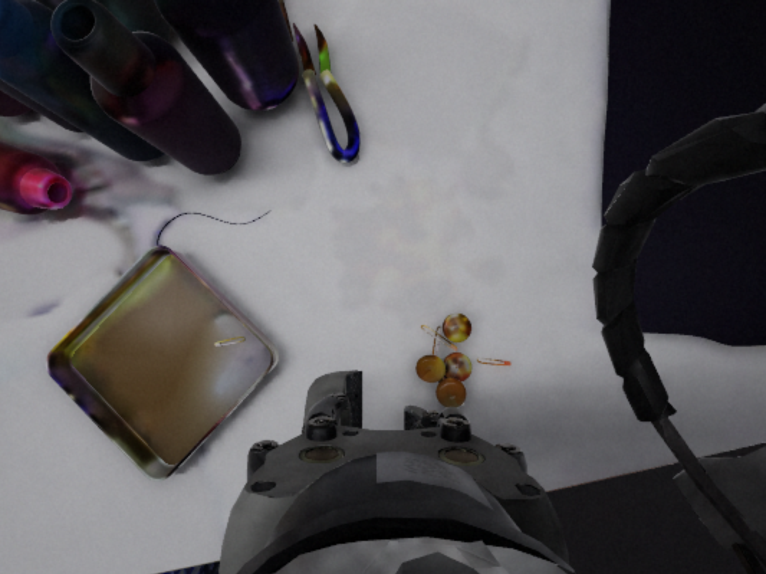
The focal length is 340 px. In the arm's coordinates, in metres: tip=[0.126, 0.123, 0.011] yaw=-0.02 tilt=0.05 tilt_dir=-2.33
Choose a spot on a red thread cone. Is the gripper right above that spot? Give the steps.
Red thread cone: pixel (17, 190)
Spot straight below the gripper: (383, 401)
Offset right in the image ≈ -0.230 m
Offset up in the image ≈ 0.137 m
Image right, in the arm's axes = (cos(yaw), sin(yaw)) = (cos(-0.02), sin(-0.02)) = (1.000, -0.020)
Image up, in the arm's axes = (-sin(yaw), cos(yaw)) = (0.020, 1.000)
Move = offset right * image right + offset up * image up = -0.230 * (1.000, -0.020) + 0.137 * (0.020, 1.000) = (-0.227, 0.142) m
Goal = tip + move = (0.126, 0.123) + (-0.227, 0.142) = (-0.101, 0.265) m
Distance to move = sqrt((-0.227)^2 + 0.142^2) = 0.268 m
Lined up (within 0.02 m)? 0.268 >= 0.02, so no
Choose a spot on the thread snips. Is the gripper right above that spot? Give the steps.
Thread snips: pixel (337, 91)
Spot straight below the gripper: (383, 401)
Offset right in the image ≈ -0.031 m
Offset up in the image ≈ 0.213 m
Image right, in the arm's axes = (cos(yaw), sin(yaw)) = (cos(-0.02), sin(-0.02)) = (1.000, -0.020)
Image up, in the arm's axes = (-sin(yaw), cos(yaw)) = (0.020, 1.000)
Move = offset right * image right + offset up * image up = -0.031 * (1.000, -0.020) + 0.213 * (0.020, 1.000) = (-0.027, 0.214) m
Goal = tip + move = (0.126, 0.123) + (-0.027, 0.214) = (0.099, 0.337) m
Distance to move = sqrt((-0.027)^2 + 0.214^2) = 0.216 m
Lined up (within 0.02 m)? 0.216 >= 0.02, so no
